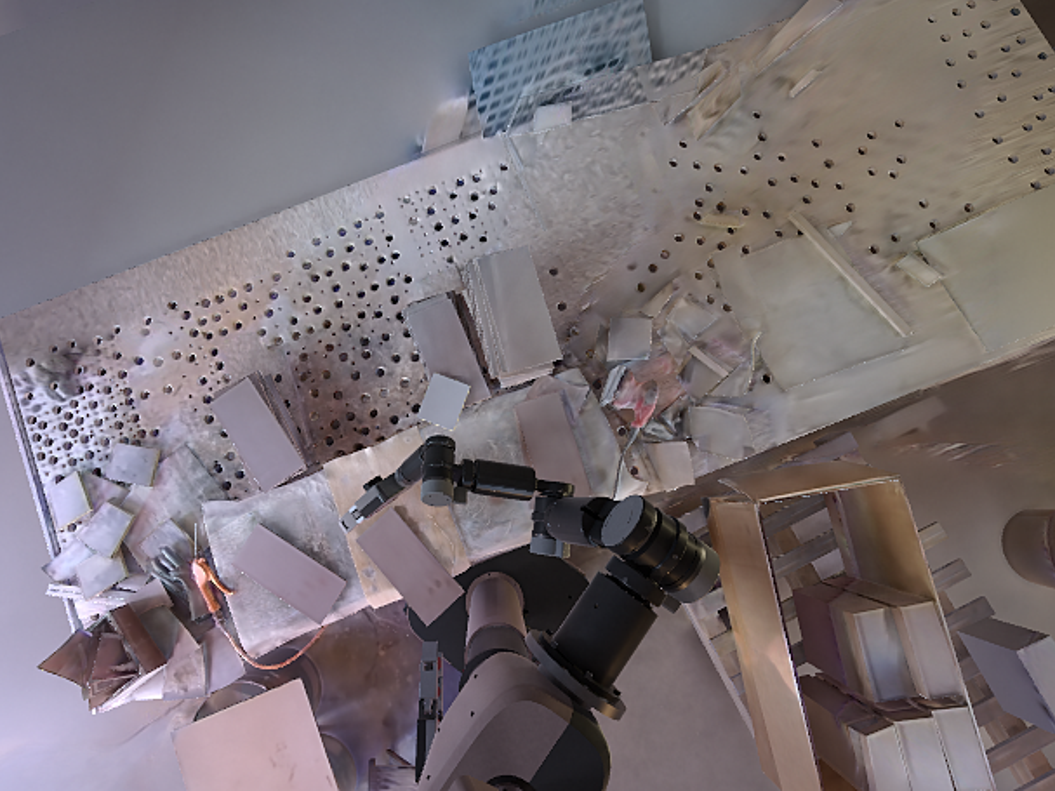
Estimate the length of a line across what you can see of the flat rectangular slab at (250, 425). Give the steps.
True span ≈ 26.9 cm
Edges: (228, 391), (285, 478)
Span in the image = sqrt((285 - 228)^2 + (478 - 391)^2) = 104 px
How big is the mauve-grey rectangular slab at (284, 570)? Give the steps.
True span ≈ 27.0 cm
Edges: (244, 544), (333, 603)
Span in the image = sqrt((333 - 244)^2 + (603 - 544)^2) = 107 px
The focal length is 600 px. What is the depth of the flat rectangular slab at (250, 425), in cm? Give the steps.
Depth = focal length * true span / span in the image = 600 * 26.9 / 104 = 155.2 cm
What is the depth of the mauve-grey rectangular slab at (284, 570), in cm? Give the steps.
Depth = focal length * true span / span in the image = 600 * 27.0 / 107 = 151.4 cm
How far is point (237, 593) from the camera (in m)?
1.505
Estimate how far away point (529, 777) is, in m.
0.769
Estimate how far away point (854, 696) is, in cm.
179.6
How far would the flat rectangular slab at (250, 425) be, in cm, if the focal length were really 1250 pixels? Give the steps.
Depth = focal length * true span / span in the image = 1250 * 26.9 / 104 = 323.3 cm
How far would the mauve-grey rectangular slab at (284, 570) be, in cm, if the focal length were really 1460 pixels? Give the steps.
Depth = focal length * true span / span in the image = 1460 * 27.0 / 107 = 368.4 cm
